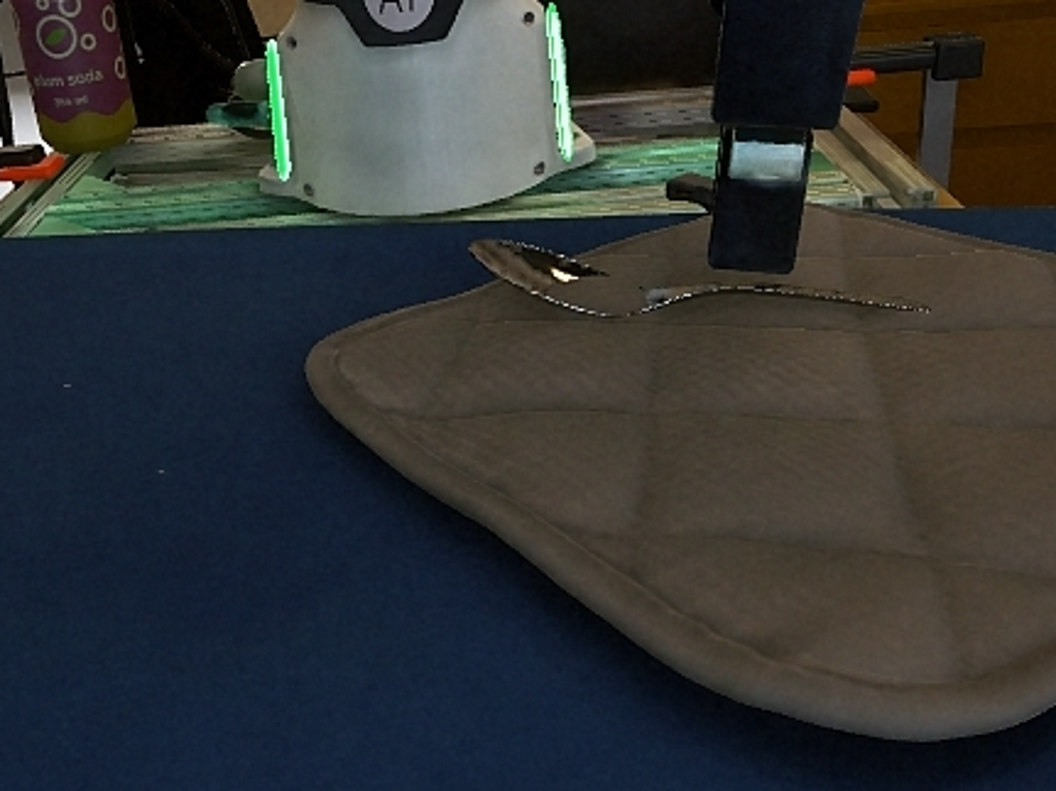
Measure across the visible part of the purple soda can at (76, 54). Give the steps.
Physical span ≈ 6.2 cm
Endpoints: (24, 65), (122, 46)
Span in pixels = √((122 − 24)² + (65 − 46)²) = 100 px
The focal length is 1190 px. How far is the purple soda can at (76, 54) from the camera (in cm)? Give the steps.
Depth = focal length × physical span / span in pixels = 1190 × 6.2 / 100 = 73.8 cm
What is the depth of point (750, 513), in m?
0.235
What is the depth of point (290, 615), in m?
0.234
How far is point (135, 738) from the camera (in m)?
0.205
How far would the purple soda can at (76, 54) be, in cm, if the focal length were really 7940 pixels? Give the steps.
Depth = focal length × physical span / span in pixels = 7940 × 6.2 / 100 = 492.3 cm
